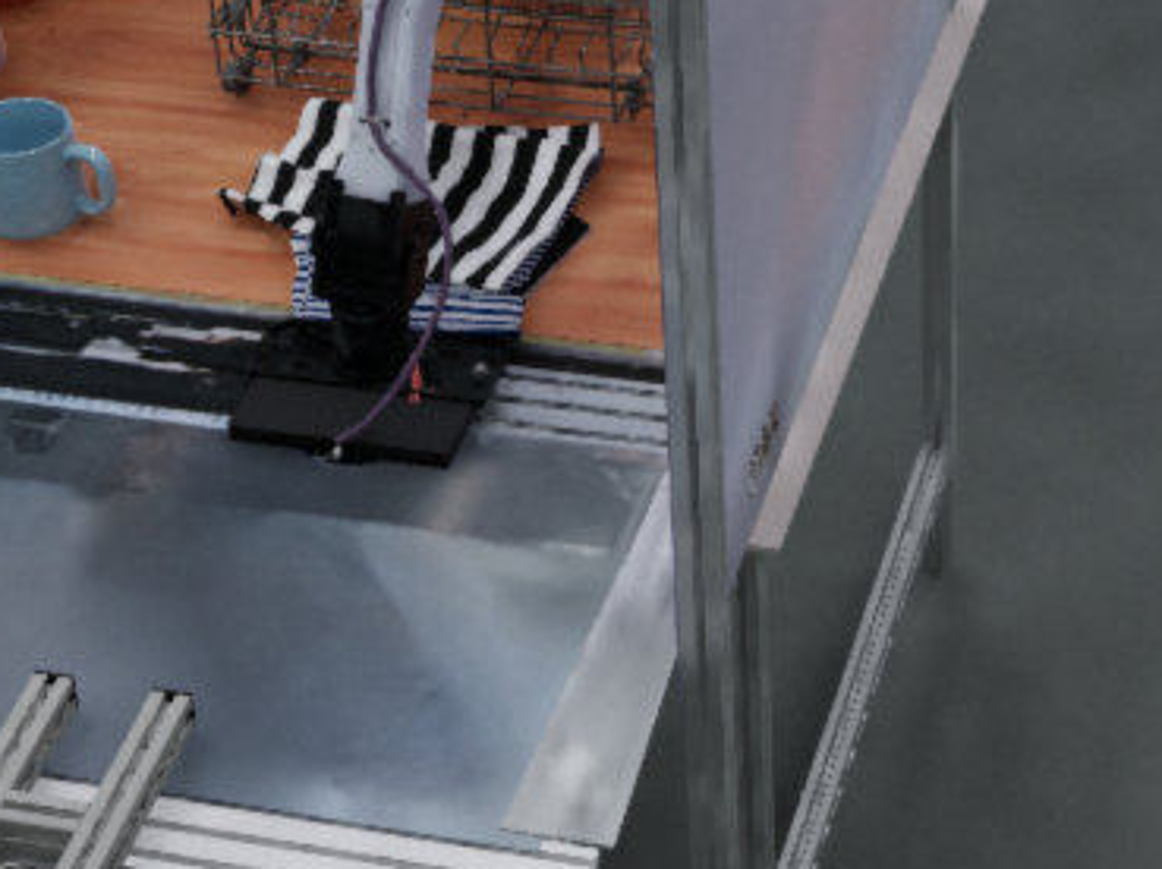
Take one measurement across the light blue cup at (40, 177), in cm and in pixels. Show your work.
Physical size ≈ 12.5 cm
Opposite edges: (40, 97), (40, 239)
Size in the image = 239 − 97 = 142 px
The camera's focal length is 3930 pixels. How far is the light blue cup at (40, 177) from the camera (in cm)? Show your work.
Distance = focal length × physical size / size in the image = 3930 × 12.5 / 142 = 346.0 cm
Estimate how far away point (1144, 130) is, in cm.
471.1
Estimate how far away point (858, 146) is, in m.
3.292
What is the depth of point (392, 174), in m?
3.021
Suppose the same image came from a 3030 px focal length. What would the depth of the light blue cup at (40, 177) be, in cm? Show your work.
Distance = focal length × physical size / size in the image = 3030 × 12.5 / 142 = 266.7 cm
